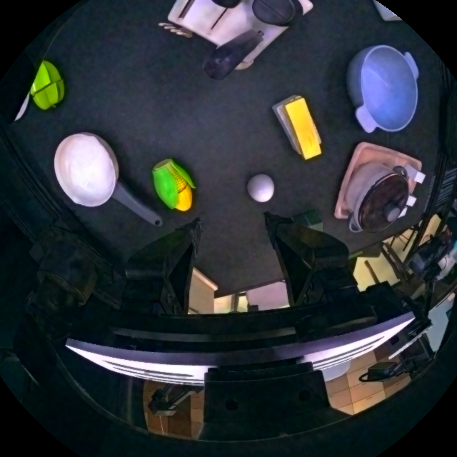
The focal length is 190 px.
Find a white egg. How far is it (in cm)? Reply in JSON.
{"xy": [256, 186], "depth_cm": 25.0}
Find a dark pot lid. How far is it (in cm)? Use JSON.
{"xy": [380, 216], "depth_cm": 23.2}
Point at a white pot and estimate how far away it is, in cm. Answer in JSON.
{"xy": [355, 191], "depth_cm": 23.9}
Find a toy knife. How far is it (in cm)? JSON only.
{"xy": [222, 58], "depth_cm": 5.5}
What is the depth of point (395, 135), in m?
0.21
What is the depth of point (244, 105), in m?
0.20
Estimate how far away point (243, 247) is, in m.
0.36
